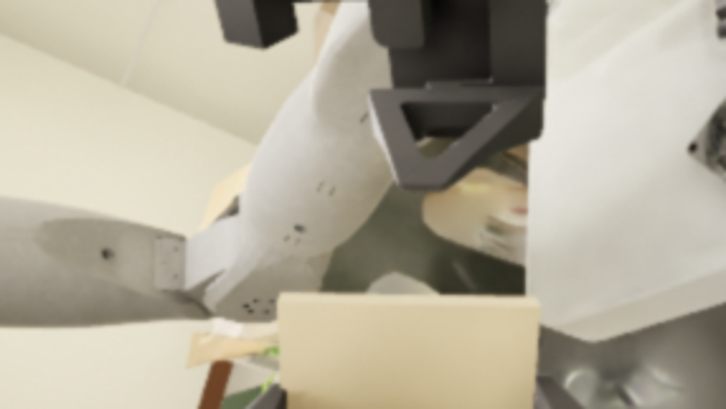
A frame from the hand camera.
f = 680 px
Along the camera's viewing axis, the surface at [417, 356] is 4.1 inches out.
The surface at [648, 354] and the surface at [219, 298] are 19.5 inches apart.
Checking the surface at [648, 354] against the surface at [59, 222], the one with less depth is the surface at [59, 222].
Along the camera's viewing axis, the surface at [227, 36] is 11.6 inches out.
